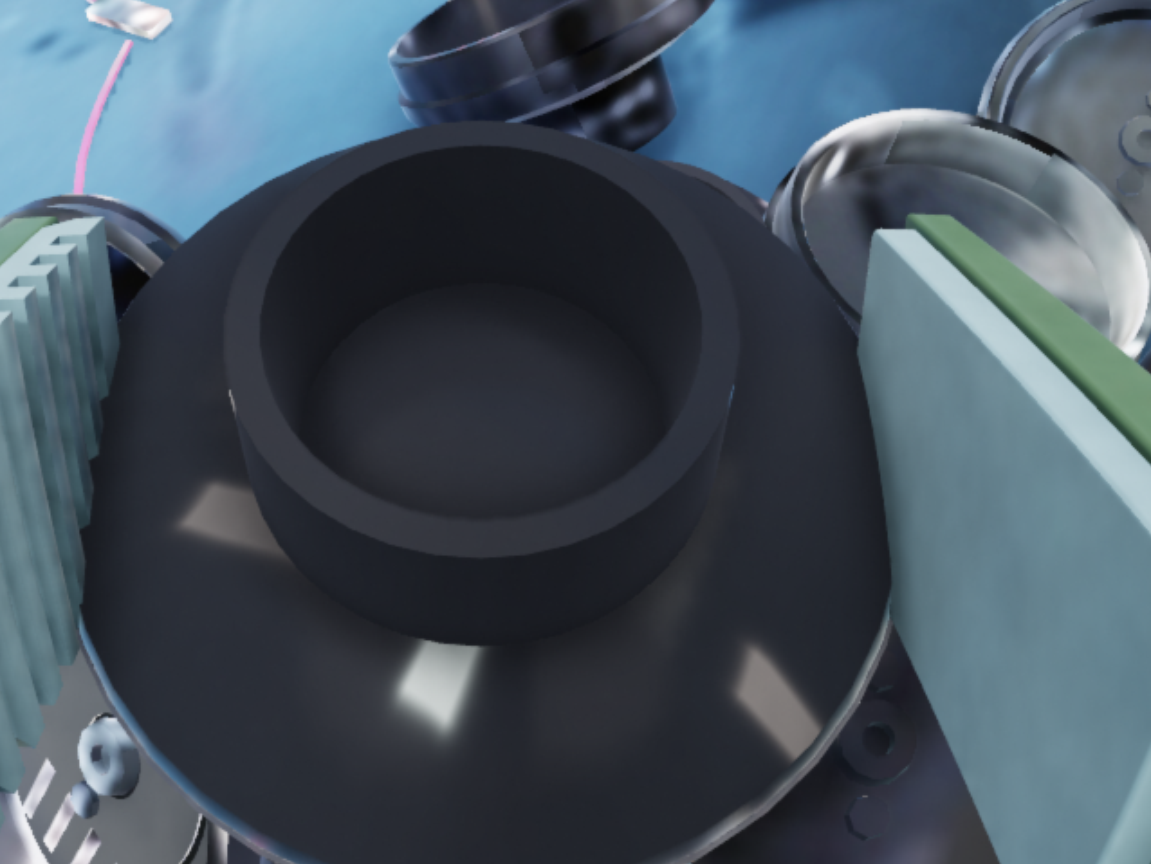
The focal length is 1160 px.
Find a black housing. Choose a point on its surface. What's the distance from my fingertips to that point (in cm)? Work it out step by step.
Where the fingertips would meet: at (482, 369), depth ~ 8.3 cm
Black housing: at (482, 413), depth ~ 7.8 cm
Forward = object depth - fingertip depth = 7.8 - 8.3 = -0.5 cm
Right of the fingertips ~ 0.0 cm
Down from the fingertips ~ 0.3 cm
Total distance = sqrt(forward**2 + right**2 + down**2) = sqrt((-0.5)**2 + 0.0**2 + 0.3**2) = 0.6 cm
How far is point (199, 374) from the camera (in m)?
0.078
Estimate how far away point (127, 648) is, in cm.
7.2
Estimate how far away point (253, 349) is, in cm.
6.4
